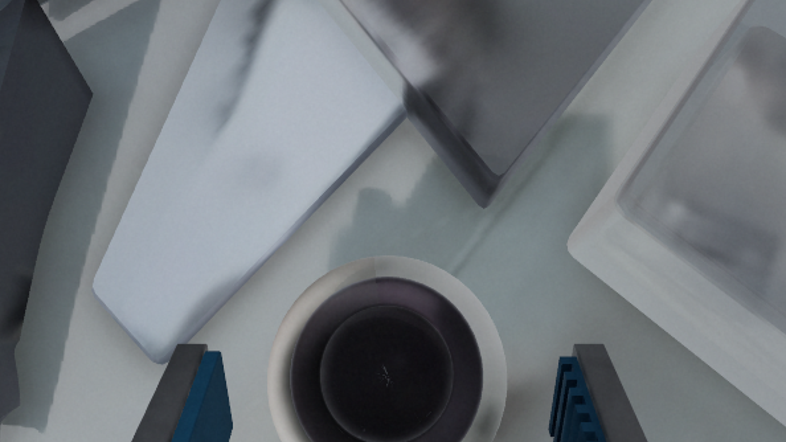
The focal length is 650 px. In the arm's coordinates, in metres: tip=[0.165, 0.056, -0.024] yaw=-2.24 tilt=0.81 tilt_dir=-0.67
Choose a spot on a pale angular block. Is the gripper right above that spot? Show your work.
Pale angular block: at (211, 175)
Spot straight below the gripper: (390, 389)
Error right in the image ≈ -0.065 m
Error up in the image ≈ 0.074 m
Image right, in the arm's axes = (cos(yaw), sin(yaw)) = (cos(-2.24), sin(-2.24)) = (-0.620, -0.784)
Image up, in the arm's axes = (-sin(yaw), cos(yaw)) = (0.784, -0.620)
Move = error right × image right + error up × image up = -0.065 × (-0.620, -0.784) + 0.074 × (0.784, -0.620) = (0.098, 0.005) m
Goal = tip + move = (0.165, 0.056) + (0.098, 0.005) = (0.263, 0.061) m
Distance to move = √(0.098² + 0.005²) = 0.098 m
Lined up (within 0.02 m)? 0.098 ≥ 0.02, so no
